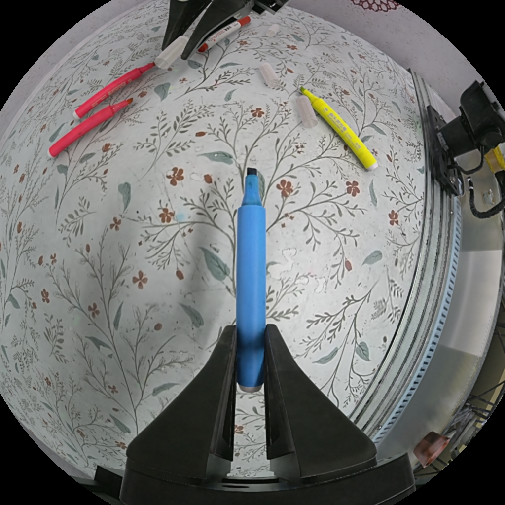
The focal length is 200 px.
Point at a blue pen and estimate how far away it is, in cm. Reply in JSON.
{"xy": [253, 246], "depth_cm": 9.4}
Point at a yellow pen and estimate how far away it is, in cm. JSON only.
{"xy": [348, 134], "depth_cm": 16.5}
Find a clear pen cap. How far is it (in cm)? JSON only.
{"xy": [309, 121], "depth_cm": 17.1}
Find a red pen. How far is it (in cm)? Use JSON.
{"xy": [135, 74], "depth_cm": 14.1}
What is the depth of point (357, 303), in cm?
17.1
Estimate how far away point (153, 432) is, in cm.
3.0
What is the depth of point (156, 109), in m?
0.154
